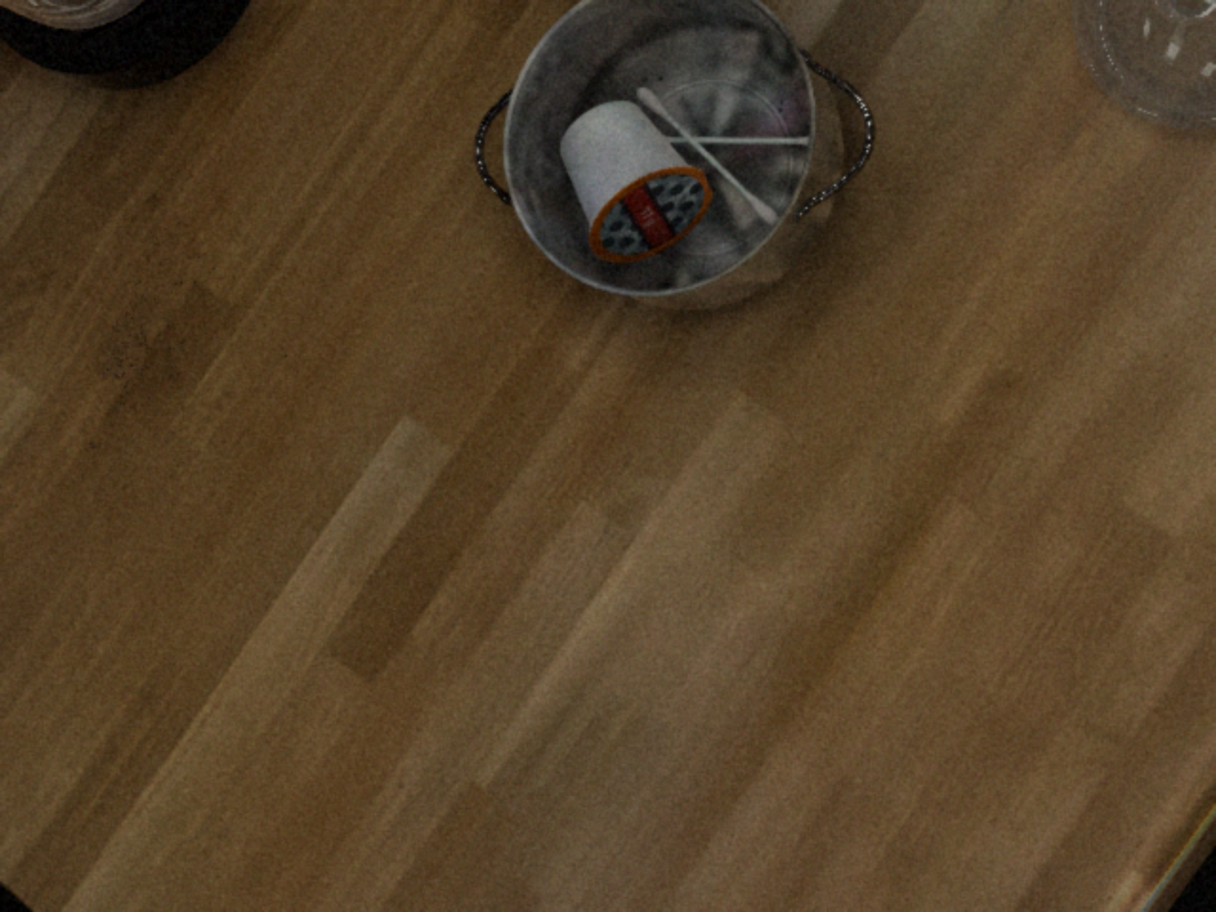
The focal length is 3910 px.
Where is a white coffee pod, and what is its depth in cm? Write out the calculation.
Pixel: (654, 187)
Endpoints: (611, 100), (661, 250)
Span in pixels = √((661 - 611)² + (250 - 100)²) = 158 px
Real span ≈ 5.9 cm
Distance = focal length · real span / span in pixels = 3910 · 5.9 / 158 = 146.0 cm
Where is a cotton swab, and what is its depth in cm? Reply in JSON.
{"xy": [766, 217], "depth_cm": 145.4}
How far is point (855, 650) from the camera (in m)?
1.423
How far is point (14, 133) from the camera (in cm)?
158.4
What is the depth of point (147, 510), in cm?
153.5
